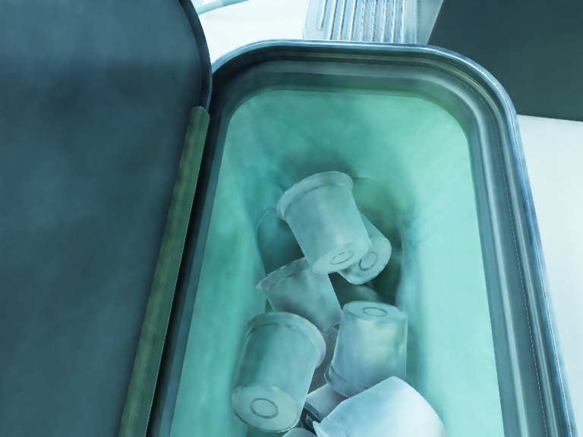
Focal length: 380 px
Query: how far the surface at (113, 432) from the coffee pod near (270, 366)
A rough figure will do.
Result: 4 in
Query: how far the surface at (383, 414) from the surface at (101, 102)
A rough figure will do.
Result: 6 in
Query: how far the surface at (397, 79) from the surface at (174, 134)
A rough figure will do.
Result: 4 in
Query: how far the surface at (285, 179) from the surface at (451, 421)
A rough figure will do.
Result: 6 in
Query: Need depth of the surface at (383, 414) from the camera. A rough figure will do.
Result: 7 in
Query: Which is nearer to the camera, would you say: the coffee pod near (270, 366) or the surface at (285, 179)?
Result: The coffee pod near (270, 366)
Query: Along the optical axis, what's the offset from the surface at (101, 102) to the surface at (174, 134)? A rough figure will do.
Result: 1 in
